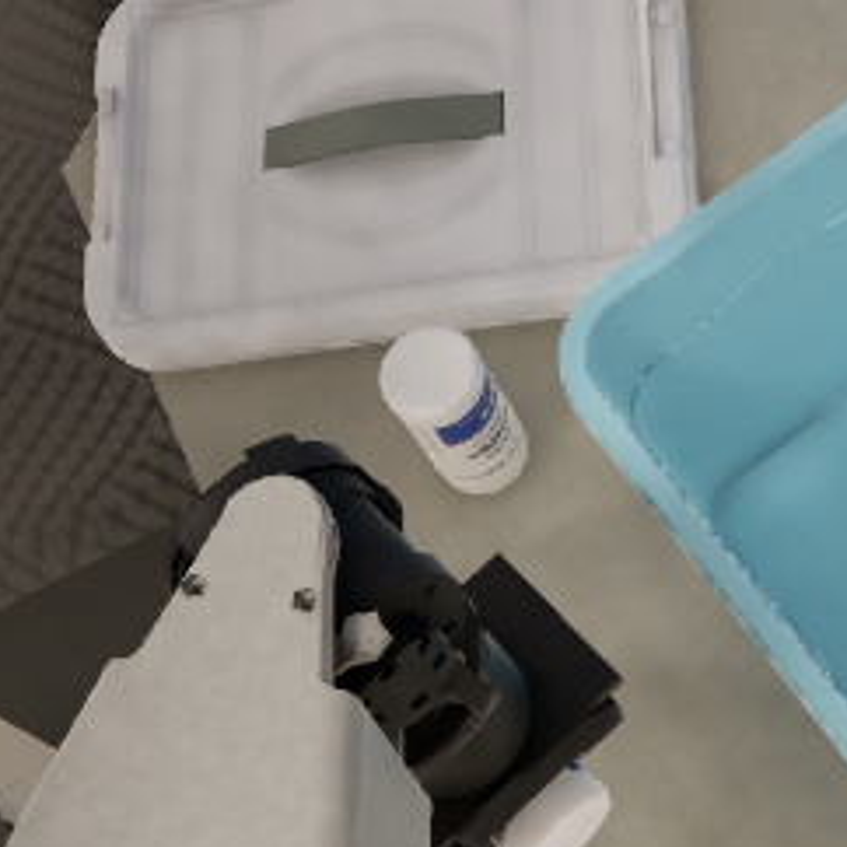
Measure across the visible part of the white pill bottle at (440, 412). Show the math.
True span ≈ 4.2 cm
Edges: (413, 433), (489, 376)
Apparent span = √((489 - 413)² + (433 - 376)²) = 95 px
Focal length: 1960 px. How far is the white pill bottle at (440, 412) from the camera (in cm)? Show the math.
Depth = focal length · true span / apparent span = 1960 · 4.2 / 95 = 86.7 cm
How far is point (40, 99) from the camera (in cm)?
138.8
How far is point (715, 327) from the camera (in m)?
0.801
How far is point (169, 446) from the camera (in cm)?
129.0
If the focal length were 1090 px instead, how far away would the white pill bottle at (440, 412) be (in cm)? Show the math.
Depth = focal length · true span / apparent span = 1090 · 4.2 / 95 = 48.2 cm
